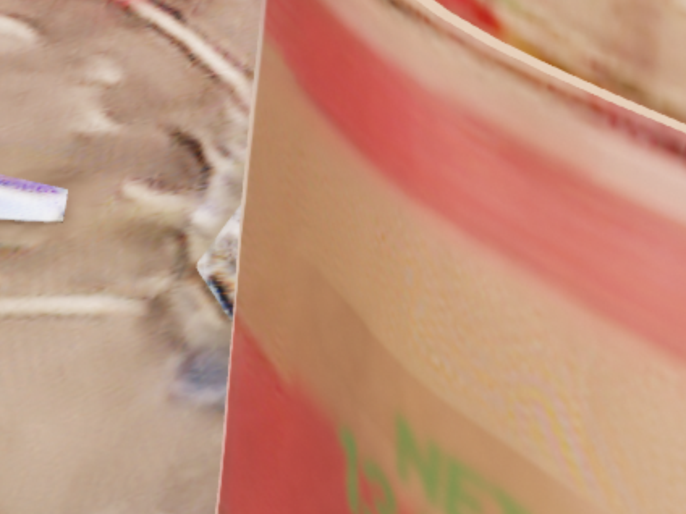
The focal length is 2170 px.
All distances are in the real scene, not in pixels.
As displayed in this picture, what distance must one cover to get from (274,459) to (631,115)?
264mm

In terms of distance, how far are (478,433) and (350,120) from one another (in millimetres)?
101

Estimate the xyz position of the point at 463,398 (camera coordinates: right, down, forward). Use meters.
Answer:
(0.035, 0.041, 0.627)

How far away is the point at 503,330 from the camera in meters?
0.602

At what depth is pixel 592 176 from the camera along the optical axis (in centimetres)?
55.6

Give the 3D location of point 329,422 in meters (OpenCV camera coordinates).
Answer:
(-0.005, 0.055, 0.718)

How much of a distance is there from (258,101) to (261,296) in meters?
0.069

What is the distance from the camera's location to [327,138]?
66.4 centimetres

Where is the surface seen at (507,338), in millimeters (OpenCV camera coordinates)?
(46, 23, 602)

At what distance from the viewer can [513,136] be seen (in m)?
0.575

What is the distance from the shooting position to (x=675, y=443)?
0.562m

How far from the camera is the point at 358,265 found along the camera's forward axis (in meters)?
0.663

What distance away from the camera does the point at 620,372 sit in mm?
570

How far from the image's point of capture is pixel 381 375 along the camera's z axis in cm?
66.3

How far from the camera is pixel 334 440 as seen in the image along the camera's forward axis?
2.355ft
